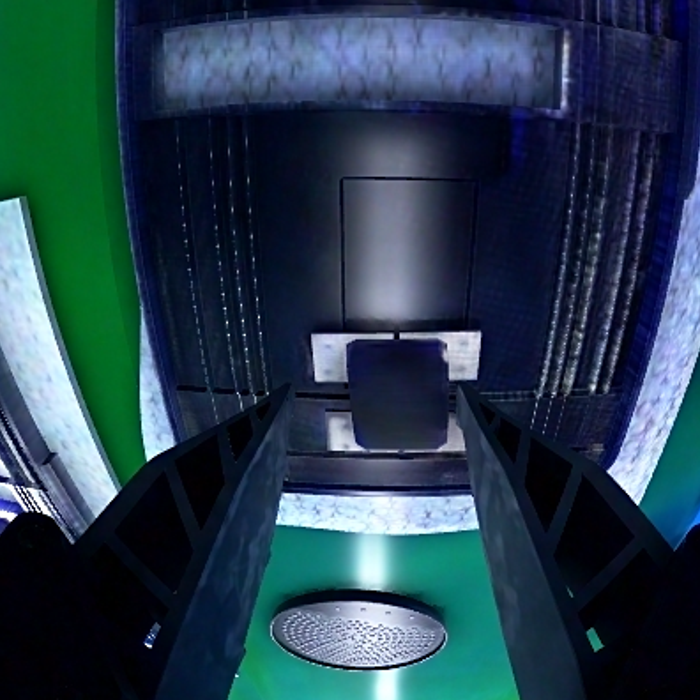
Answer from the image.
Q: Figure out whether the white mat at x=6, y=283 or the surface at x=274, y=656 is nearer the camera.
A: The white mat at x=6, y=283.
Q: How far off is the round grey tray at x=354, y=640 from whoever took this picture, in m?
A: 0.24 meters.
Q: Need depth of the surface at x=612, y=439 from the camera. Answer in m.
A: 0.15 meters.
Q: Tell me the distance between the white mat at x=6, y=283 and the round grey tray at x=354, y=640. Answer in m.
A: 0.25 meters.
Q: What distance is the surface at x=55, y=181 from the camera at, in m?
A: 0.13 meters.
